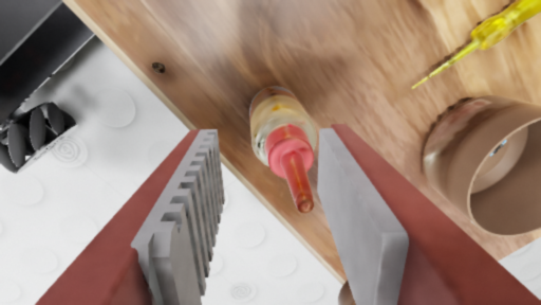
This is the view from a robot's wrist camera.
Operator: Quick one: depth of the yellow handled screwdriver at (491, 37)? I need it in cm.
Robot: 20.1 centimeters
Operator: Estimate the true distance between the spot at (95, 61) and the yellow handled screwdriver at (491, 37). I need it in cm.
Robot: 68.6 centimeters
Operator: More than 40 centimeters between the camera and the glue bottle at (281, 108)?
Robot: nope
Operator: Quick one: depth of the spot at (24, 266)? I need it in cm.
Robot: 81.0 centimeters
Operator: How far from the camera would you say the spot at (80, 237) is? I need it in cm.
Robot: 79.2 centimeters
